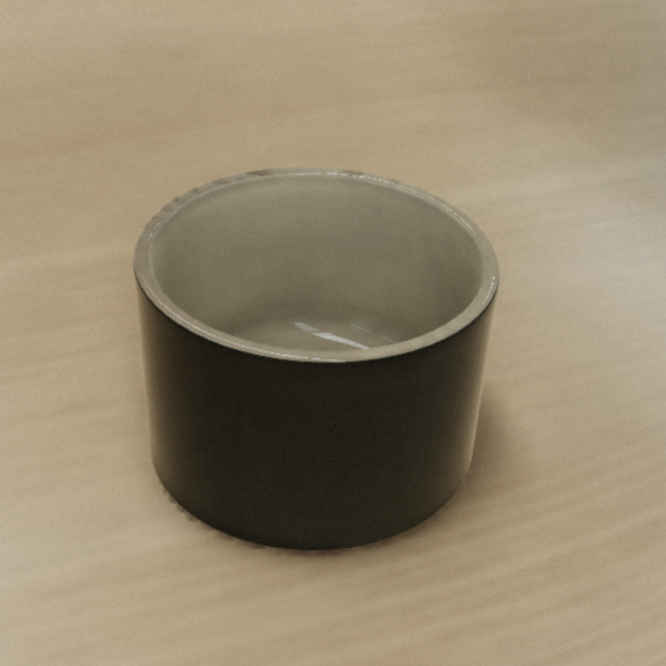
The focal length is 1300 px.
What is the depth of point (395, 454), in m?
0.198
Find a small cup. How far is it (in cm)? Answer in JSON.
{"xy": [250, 357], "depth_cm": 18.2}
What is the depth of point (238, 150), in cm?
30.8
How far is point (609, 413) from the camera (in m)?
0.243
